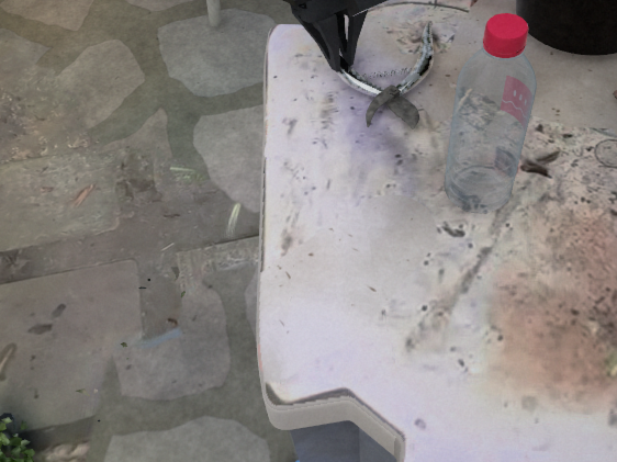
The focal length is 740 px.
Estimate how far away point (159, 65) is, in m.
1.887
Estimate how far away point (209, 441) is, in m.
1.274
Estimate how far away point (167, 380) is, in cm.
135.0
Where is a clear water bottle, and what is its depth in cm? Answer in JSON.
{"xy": [491, 164], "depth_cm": 62.5}
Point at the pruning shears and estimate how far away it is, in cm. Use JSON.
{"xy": [418, 71], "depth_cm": 79.1}
